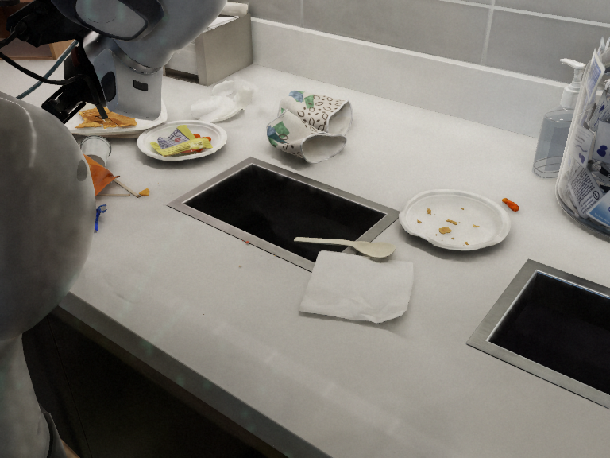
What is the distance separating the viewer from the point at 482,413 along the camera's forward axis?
22.97 inches

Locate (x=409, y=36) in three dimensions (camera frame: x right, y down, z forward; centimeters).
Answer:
(19.6, -35.9, 115.3)

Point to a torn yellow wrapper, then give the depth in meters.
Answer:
(181,145), 1.024 meters

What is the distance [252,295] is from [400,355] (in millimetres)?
190

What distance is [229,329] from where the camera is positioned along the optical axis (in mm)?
679

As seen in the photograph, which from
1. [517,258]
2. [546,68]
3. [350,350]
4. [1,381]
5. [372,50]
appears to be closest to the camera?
[1,381]

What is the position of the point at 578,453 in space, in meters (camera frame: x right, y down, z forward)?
(0.243, 0.199, 0.546)

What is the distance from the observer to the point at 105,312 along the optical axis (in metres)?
0.704

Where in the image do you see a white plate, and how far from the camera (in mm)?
[447, 202], 889 mm

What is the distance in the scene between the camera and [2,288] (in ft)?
0.714

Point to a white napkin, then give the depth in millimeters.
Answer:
(382, 279), 745 millimeters

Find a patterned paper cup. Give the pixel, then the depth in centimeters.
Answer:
[292, 130], 101.6 centimeters

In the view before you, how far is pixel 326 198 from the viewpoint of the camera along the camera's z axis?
0.930 m

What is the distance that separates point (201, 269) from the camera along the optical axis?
77.0cm

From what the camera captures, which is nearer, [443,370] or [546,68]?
[443,370]

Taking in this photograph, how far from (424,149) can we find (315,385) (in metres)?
0.549

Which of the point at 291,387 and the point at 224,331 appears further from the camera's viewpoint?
the point at 224,331

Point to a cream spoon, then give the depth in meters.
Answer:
[378,248], 0.799 meters

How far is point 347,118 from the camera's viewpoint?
112.4cm

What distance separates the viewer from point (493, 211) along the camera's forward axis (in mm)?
855

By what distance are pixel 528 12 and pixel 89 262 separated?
784 millimetres

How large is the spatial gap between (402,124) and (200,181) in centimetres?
39.8
